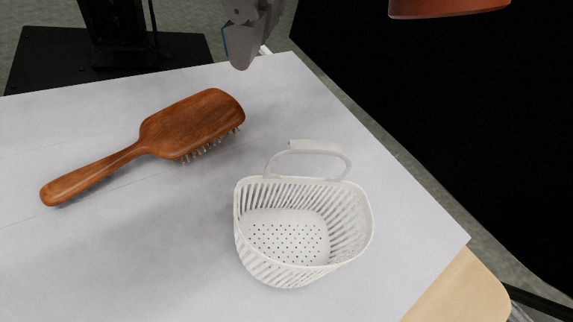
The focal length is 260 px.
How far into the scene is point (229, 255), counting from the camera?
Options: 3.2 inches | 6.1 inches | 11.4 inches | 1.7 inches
11.4 inches
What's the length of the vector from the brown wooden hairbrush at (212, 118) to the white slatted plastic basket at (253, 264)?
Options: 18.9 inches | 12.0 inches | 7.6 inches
7.6 inches
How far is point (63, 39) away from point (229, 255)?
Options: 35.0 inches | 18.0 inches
35.0 inches
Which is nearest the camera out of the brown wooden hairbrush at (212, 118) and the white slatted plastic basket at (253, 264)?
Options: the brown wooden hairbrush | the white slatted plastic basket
the white slatted plastic basket
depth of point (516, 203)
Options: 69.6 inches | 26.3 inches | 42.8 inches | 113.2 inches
42.8 inches
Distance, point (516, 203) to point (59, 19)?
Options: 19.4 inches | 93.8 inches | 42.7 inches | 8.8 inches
93.8 inches
